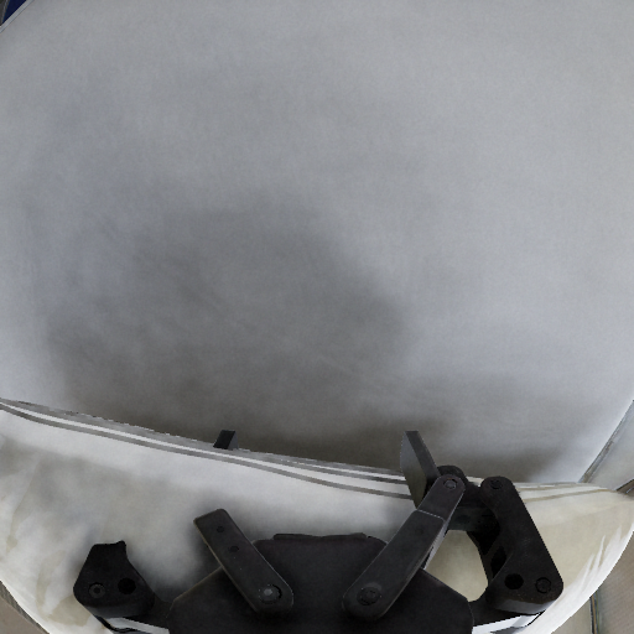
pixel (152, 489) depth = 85 mm
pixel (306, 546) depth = 79 mm
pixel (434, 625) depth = 49 mm
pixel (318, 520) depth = 101 mm
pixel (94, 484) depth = 75 mm
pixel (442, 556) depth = 97 mm
